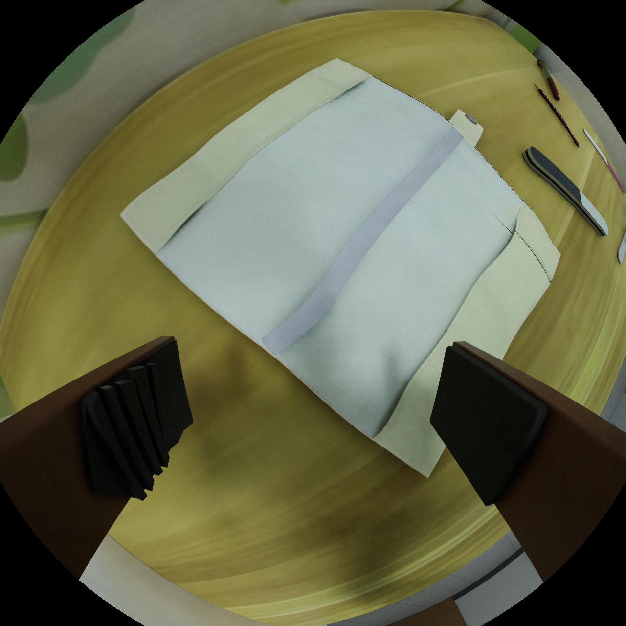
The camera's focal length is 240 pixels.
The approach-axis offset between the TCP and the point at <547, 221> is 8.7 cm.
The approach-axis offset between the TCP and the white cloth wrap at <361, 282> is 6.7 cm.
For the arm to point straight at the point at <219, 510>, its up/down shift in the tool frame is 13.6 cm down.
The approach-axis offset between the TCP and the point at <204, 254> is 5.7 cm.
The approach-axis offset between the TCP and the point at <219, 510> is 4.2 cm.
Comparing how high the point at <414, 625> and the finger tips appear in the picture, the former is lower.
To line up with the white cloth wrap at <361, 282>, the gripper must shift right.
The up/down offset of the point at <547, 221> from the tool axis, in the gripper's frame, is 8.4 cm up.
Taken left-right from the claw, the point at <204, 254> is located 5.4 cm left.
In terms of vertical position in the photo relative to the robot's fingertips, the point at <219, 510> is further down.
